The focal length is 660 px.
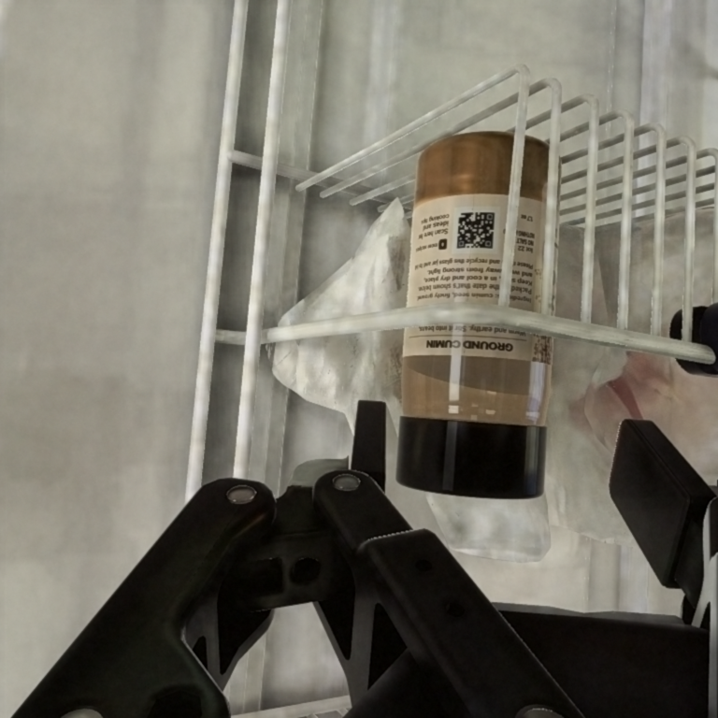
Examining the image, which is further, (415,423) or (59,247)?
(59,247)

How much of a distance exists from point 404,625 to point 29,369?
0.163 m

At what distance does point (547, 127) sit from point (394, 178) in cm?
9.8

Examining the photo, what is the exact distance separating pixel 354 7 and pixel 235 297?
14.0 centimetres

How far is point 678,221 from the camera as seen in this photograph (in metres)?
0.251

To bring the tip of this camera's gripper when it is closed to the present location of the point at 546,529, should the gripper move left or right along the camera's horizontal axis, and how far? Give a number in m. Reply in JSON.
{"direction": "right", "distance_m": 0.030}

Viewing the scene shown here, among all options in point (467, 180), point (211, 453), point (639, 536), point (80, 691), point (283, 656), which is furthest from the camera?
point (283, 656)

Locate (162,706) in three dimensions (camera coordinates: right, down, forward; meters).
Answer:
(-0.022, 0.039, 0.075)

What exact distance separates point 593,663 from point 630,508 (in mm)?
74

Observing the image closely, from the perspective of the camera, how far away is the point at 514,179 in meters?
0.149

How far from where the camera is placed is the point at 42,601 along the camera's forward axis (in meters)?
0.204

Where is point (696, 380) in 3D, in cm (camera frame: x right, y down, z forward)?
(13.2, 0.8, 25.8)

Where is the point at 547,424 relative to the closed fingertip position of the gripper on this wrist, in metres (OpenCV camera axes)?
(0.039, 0.006, 0.088)

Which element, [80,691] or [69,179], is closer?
[80,691]

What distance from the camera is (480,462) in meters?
0.177

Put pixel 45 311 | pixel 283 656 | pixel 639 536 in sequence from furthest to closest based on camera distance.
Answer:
pixel 283 656, pixel 45 311, pixel 639 536

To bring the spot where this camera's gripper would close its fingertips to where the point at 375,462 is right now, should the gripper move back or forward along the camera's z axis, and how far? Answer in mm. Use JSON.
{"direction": "back", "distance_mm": 37}

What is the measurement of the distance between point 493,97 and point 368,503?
252 millimetres

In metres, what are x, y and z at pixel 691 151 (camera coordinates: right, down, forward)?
(0.092, -0.057, 0.182)

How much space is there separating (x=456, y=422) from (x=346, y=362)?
0.175 ft

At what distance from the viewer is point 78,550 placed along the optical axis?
209 millimetres

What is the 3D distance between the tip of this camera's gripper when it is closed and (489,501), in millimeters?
81

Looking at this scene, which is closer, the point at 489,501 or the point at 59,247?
the point at 59,247

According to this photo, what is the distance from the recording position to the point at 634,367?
278mm

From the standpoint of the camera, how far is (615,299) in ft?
0.885

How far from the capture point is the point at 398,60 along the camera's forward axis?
283 mm

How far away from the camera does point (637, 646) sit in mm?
90
